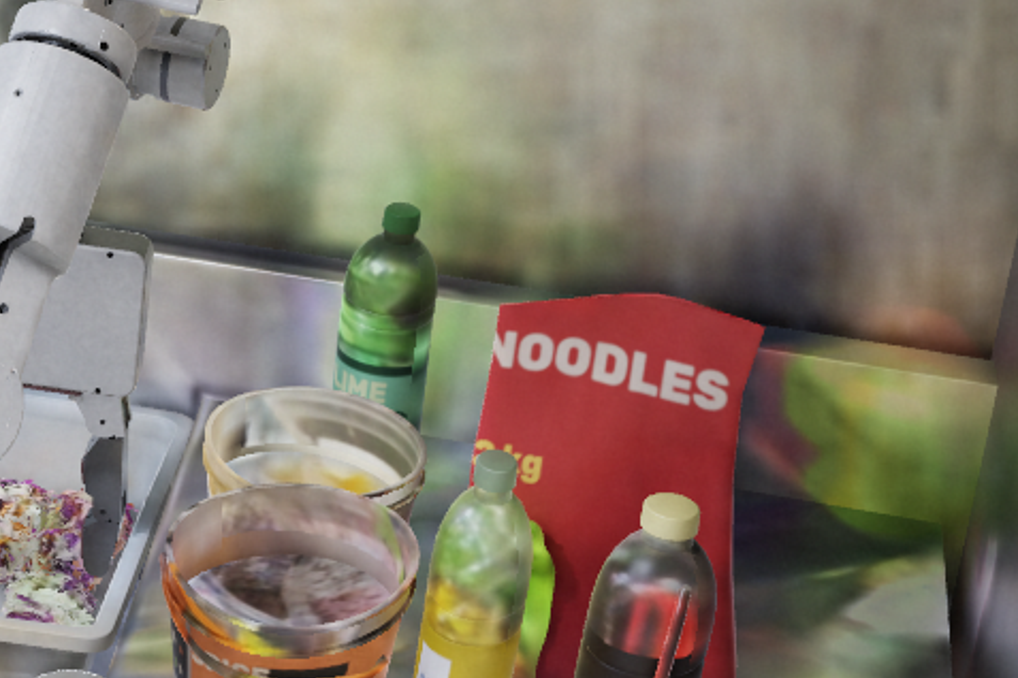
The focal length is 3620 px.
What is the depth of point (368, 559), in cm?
263.9
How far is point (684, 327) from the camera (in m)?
2.616
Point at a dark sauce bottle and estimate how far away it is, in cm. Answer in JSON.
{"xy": [651, 574], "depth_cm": 249.7}
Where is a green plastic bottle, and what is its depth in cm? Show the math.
Position in the image: (393, 316)
Endpoints: (339, 323), (431, 334)
Span in the image = sqrt((431 - 339)^2 + (334 - 323)^2) = 93 px
Real span ≈ 7.5 cm
Depth = focal length * real span / span in the image = 3620 * 7.5 / 93 = 291.9 cm
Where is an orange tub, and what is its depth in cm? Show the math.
Position in the image: (250, 612)
Endpoints: (170, 639), (394, 639)
Span in the image = 394 - 170 = 224 px
Real span ≈ 15.8 cm
Depth = focal length * real span / span in the image = 3620 * 15.8 / 224 = 255.3 cm
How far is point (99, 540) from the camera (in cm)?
290.4
